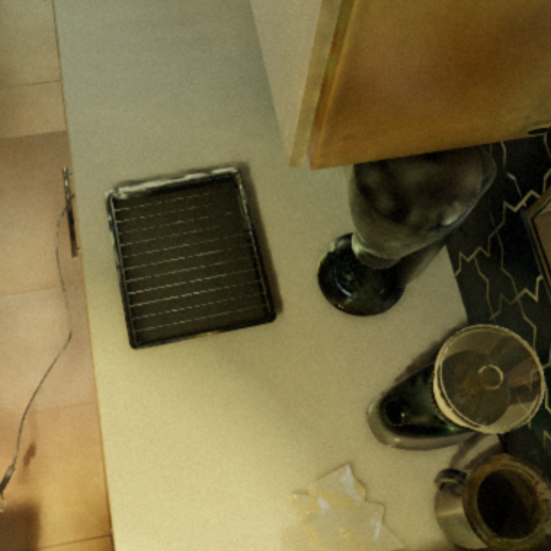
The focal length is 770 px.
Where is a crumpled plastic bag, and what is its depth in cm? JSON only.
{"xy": [322, 519], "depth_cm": 119.0}
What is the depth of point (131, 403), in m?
1.26
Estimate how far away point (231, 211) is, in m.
1.39
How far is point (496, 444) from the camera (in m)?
1.26
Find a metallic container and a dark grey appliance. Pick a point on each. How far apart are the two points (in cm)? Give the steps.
Metallic container: at (471, 503), depth: about 104.8 cm
Dark grey appliance: at (400, 201), depth: about 94.6 cm
Difference across the image: about 42.3 cm
Depth difference = 104.8 - 94.6 = 10.2 cm
Total distance = sqrt(difference across the image^2 + depth difference^2) = sqrt(42.3^2 + 10.2^2) = 43.5 cm
